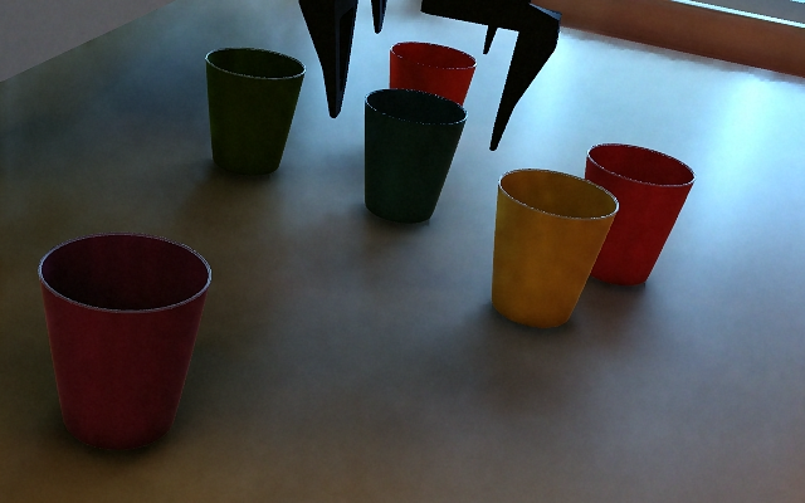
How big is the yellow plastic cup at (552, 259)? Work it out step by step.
Actual size: about 10.6 cm
Endpoints: (547, 327), (560, 172)
Apparent size = sqrt((560 - 547)^2 + (327 - 172)^2) = 156 px
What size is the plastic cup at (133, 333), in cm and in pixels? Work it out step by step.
Actual size: about 10.5 cm
Endpoints: (118, 232), (151, 443)
Apparent size = sqrt((151 - 118)^2 + (443 - 232)^2) = 214 px
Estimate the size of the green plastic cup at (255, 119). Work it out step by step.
Actual size: about 10.8 cm
Endpoints: (255, 47), (255, 175)
Apparent size = 175 - 47 = 128 px
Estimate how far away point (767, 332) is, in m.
0.723
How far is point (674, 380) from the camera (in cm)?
64.4
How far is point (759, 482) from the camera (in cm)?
56.1
